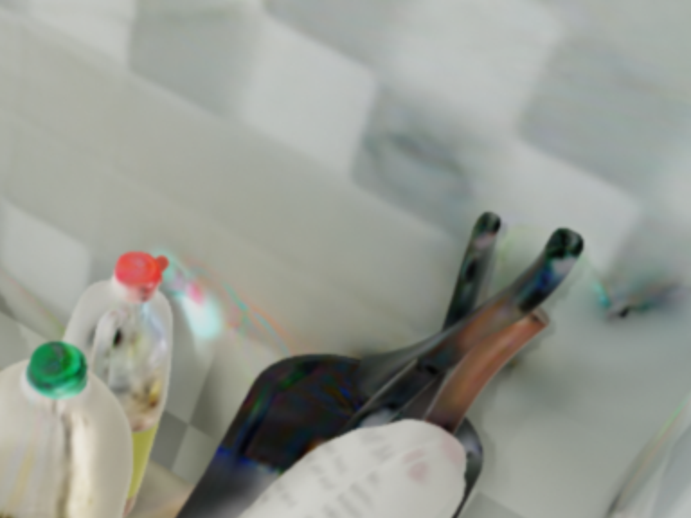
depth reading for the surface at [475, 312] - 0.649 m
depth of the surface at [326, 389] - 0.719 m
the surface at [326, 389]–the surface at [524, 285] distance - 0.162 m
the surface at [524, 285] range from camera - 0.612 m
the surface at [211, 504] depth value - 0.679 m
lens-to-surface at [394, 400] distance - 0.663 m
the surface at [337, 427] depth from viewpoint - 0.697 m
